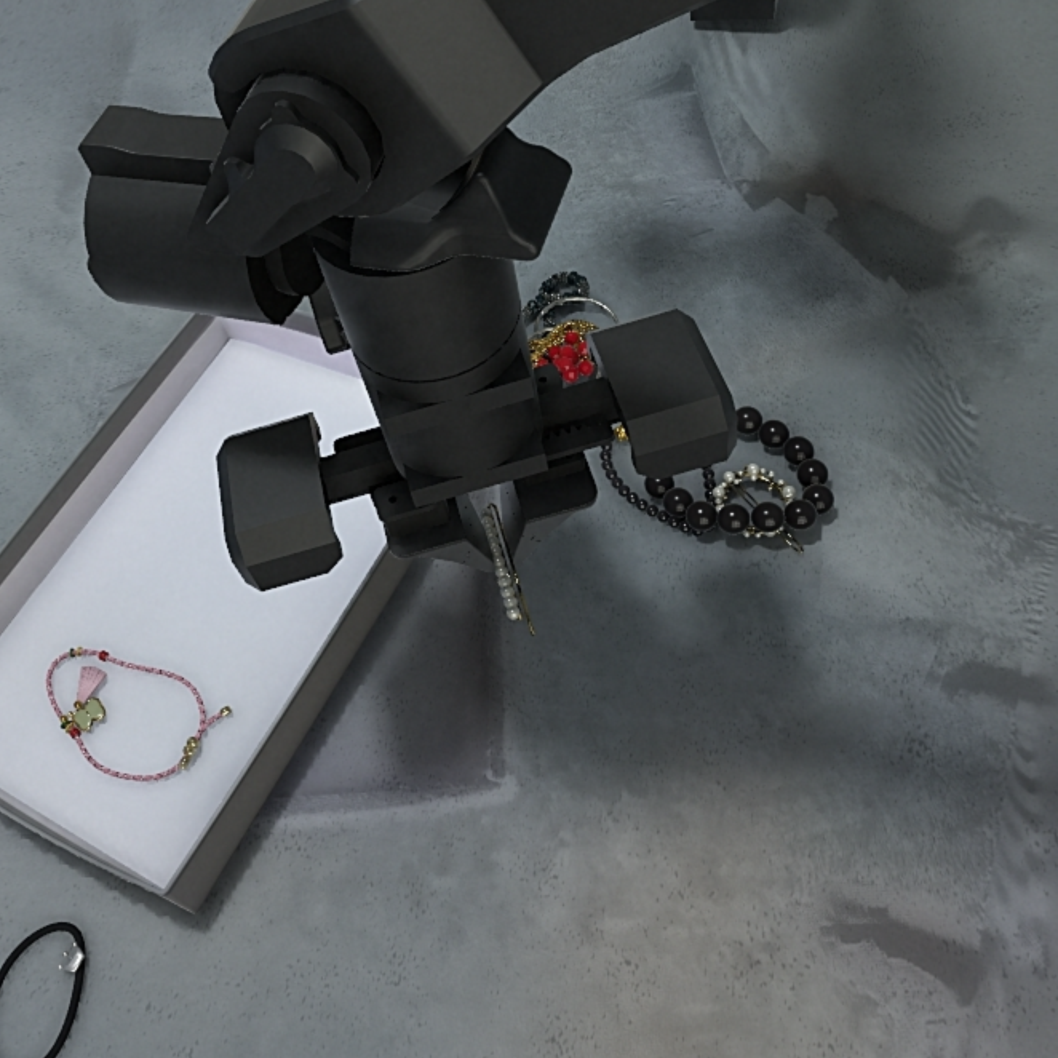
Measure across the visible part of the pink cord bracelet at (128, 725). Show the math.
Real span ≈ 5.8 cm
Edges: (112, 776), (147, 666)
Apparent span = √((147 − 112)² + (776 − 666)²) = 115 px
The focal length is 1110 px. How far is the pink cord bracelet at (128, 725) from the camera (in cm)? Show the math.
Depth = focal length × real span ÷ apparent span = 1110 × 5.8 ÷ 115 = 56.0 cm
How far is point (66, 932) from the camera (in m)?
0.510
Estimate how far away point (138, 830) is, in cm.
52.6
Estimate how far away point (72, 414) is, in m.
0.710
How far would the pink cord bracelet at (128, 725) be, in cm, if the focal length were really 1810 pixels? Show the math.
Depth = focal length × real span ÷ apparent span = 1810 × 5.8 ÷ 115 = 91.3 cm
